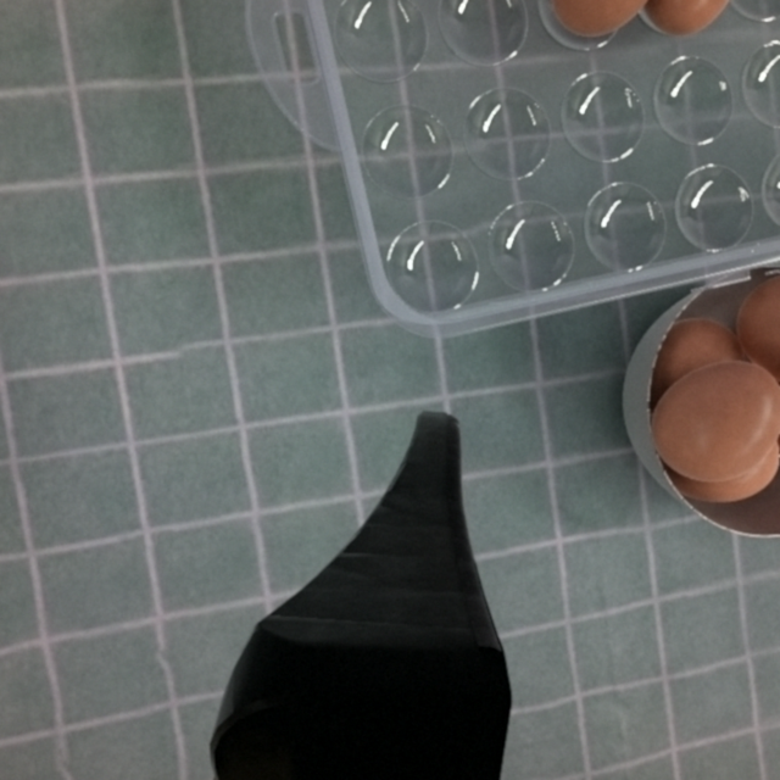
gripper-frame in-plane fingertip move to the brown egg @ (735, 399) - Right by 7.8 cm, then down by 4.2 cm.
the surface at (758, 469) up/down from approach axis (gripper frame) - Down by 8.6 cm.
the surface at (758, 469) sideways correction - Right by 10.8 cm.
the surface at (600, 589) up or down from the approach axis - Down.
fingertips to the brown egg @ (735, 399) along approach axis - 9.1 cm.
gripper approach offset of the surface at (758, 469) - 10.6 cm.
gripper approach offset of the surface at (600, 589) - 10.8 cm.
